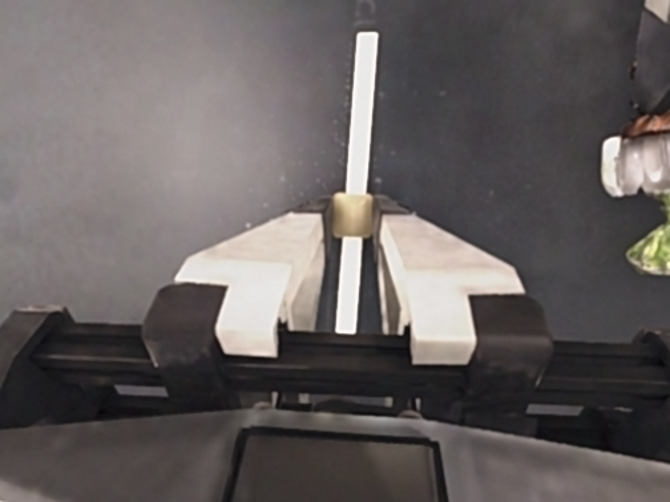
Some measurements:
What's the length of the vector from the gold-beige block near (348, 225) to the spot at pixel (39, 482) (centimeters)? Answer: 12.0cm.
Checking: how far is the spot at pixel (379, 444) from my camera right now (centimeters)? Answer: 5.6cm.
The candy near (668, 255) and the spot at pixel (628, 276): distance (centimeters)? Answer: 6.1cm.
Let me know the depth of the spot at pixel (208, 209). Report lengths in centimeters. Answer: 20.4cm.
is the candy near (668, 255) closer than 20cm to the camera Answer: Yes.
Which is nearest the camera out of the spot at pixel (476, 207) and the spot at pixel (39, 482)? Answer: The spot at pixel (39, 482).
